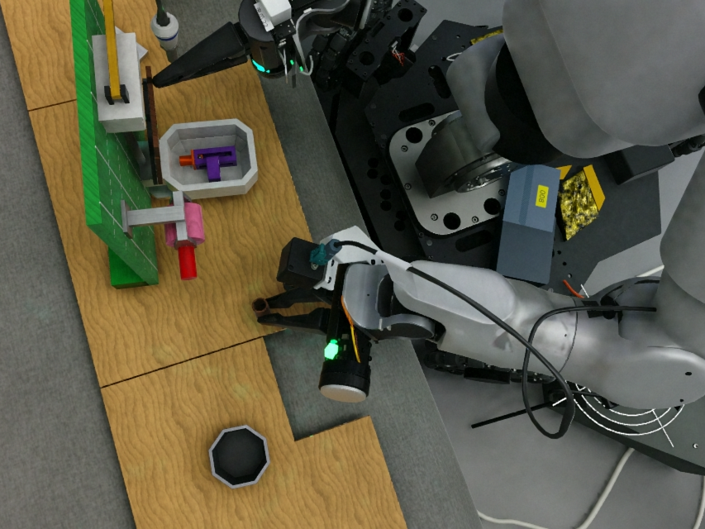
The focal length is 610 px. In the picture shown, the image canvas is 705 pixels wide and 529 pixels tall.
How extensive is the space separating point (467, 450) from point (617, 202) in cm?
46.3

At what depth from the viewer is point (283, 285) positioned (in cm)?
62.6

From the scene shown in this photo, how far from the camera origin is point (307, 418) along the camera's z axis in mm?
631

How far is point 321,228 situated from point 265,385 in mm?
190

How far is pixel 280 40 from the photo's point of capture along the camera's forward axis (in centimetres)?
47.3

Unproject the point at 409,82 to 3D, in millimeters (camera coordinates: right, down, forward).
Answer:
(90, -290, 974)

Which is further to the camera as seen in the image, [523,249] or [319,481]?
[523,249]

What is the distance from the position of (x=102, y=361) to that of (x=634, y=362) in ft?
1.549

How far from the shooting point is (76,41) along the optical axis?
16.22 inches

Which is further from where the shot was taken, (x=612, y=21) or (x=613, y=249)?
(x=613, y=249)

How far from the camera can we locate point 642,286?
1.567ft

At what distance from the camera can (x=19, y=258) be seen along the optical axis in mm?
615

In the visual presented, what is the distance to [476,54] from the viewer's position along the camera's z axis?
0.648 meters

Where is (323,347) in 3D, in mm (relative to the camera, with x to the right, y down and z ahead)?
(-31, 89, 654)

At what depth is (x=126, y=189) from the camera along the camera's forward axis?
0.496m

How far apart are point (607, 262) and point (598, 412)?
0.315 m

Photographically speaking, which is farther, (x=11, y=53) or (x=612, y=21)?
(x=11, y=53)
